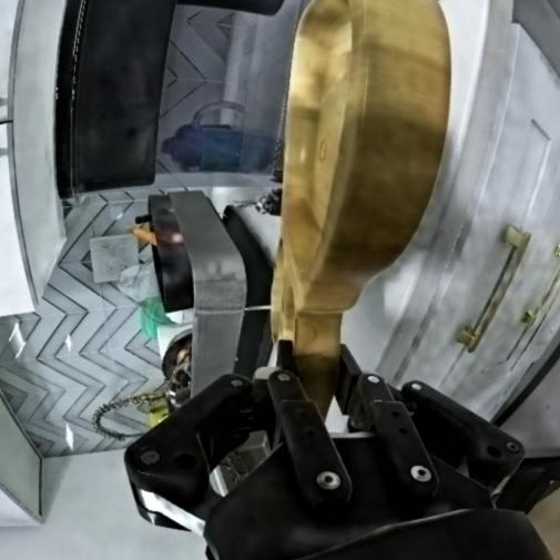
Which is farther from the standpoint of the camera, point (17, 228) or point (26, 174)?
point (26, 174)

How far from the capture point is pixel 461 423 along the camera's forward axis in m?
0.095

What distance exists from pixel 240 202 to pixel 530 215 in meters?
0.331

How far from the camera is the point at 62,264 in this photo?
0.676m

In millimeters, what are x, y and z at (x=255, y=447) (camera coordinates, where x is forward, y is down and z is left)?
(1155, 675, 96)

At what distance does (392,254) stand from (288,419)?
0.184 feet

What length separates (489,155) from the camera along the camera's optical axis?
0.707 ft

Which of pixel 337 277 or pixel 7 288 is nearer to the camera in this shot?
pixel 337 277

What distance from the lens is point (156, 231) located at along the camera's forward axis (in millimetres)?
409

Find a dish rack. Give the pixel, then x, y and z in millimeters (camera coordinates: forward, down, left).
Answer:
[207,253], at (379, -33, 87)

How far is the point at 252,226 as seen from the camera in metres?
0.529

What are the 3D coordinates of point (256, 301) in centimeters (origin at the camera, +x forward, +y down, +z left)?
(51.3, 3.4, 3.8)

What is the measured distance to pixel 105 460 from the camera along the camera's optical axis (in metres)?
1.001

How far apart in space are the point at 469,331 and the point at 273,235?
0.292 m

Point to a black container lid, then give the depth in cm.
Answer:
(63, 174), 19.8 cm

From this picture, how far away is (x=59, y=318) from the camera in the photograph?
2.399 ft

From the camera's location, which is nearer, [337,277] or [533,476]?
[337,277]

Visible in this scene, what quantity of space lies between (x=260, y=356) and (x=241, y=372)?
12.5 centimetres

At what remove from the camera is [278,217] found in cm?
43.6
